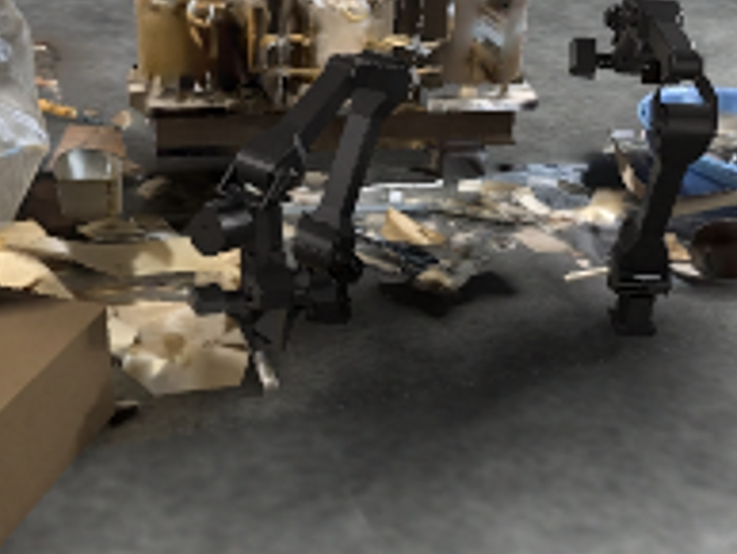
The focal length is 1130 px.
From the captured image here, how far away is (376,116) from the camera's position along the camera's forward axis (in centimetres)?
158.5

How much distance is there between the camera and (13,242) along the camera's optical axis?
1.689m

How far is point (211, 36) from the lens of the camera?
6.388ft

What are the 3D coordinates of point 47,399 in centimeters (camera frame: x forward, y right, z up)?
(128.6, -34.8, -13.4)

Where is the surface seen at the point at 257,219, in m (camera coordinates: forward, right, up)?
(1.448, -0.137, 0.073)

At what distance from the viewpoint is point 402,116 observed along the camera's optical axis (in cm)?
214.5

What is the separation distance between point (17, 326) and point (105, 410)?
0.163 m

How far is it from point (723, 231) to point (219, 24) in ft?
3.005

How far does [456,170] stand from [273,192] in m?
0.783

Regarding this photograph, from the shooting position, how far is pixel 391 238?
1.900 metres

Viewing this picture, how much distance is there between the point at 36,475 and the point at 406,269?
70.8 cm

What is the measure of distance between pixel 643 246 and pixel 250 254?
57.0 centimetres

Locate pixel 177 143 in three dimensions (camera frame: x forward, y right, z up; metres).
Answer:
(2.072, -0.338, 0.240)

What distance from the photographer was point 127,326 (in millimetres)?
1555

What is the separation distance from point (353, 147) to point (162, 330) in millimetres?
361

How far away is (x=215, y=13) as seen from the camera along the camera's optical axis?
193.0 centimetres

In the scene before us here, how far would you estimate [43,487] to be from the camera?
131.6 cm

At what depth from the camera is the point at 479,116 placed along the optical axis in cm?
218.1
